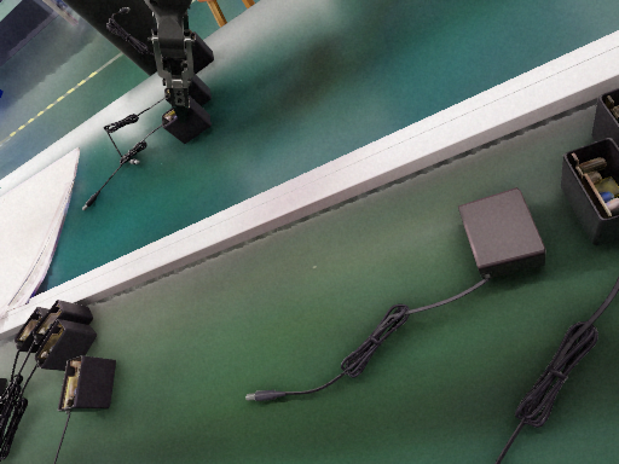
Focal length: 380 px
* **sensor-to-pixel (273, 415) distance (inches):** 11.8
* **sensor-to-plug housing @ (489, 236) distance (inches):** 9.7
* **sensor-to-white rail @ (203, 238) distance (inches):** 15.7
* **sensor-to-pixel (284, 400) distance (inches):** 11.8
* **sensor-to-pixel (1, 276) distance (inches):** 24.4
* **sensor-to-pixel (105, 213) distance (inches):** 21.8
